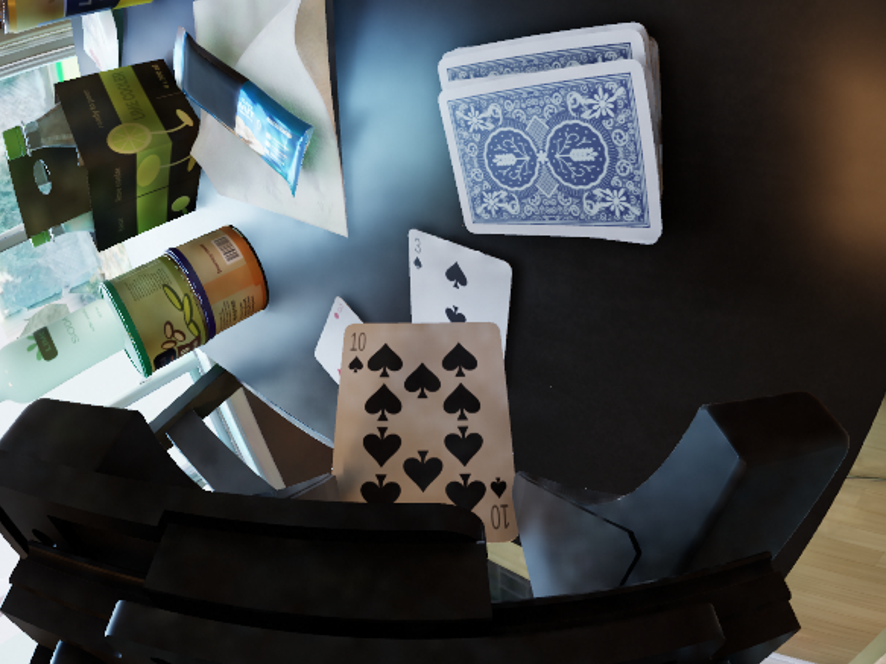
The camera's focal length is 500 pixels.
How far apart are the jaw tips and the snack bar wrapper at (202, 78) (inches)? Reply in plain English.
approx 10.7 in
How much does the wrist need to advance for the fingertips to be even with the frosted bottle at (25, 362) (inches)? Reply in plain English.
Close to 4.5 in.
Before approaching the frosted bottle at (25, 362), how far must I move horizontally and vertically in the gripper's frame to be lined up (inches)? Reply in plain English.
Move the gripper 11.5 in to the left and 1.9 in down.
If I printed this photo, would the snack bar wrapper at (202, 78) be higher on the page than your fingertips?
Yes.
